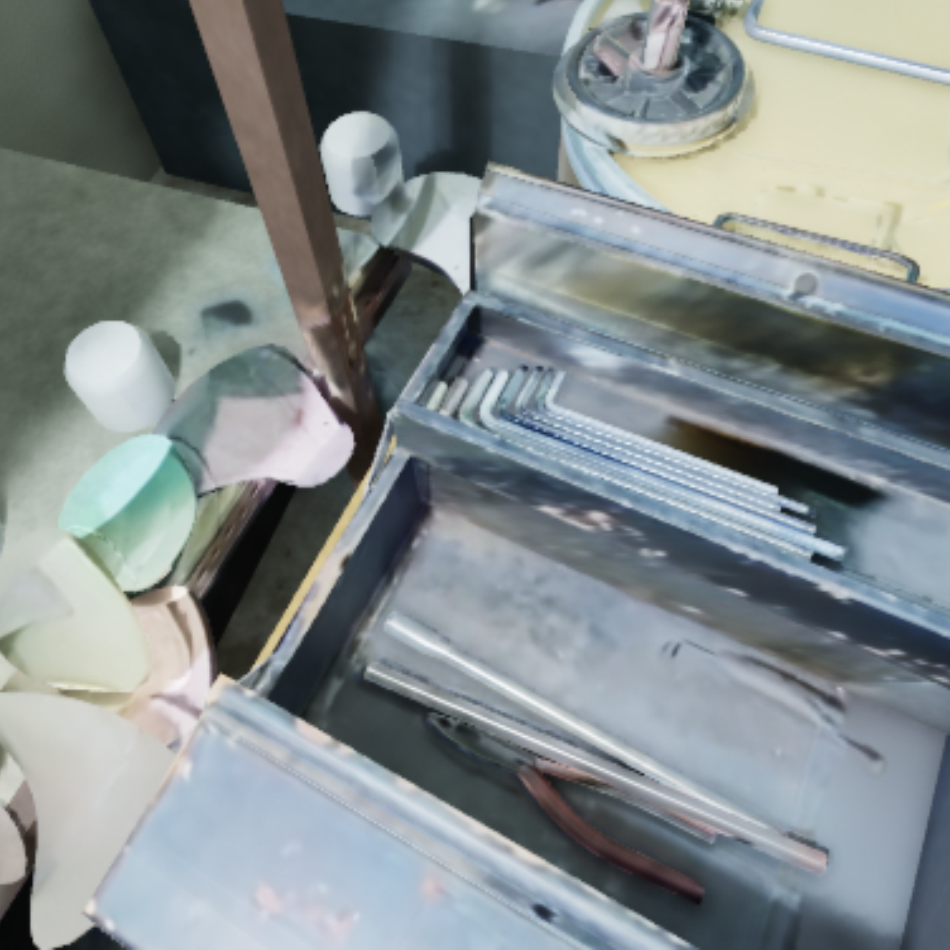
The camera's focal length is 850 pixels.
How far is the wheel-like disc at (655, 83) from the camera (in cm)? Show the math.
True size ≈ 11.7 cm
Edge pixels: (581, 133), (727, 36)
Size in pixels = sqrt((727 - 581)^2 + (133 - 36)^2) = 175 px
Distance from the camera = focal length * true size / size in pixels = 850 * 11.7 / 175 = 56.8 cm
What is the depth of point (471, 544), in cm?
60.0
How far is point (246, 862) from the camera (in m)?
0.369
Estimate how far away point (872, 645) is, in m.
0.426
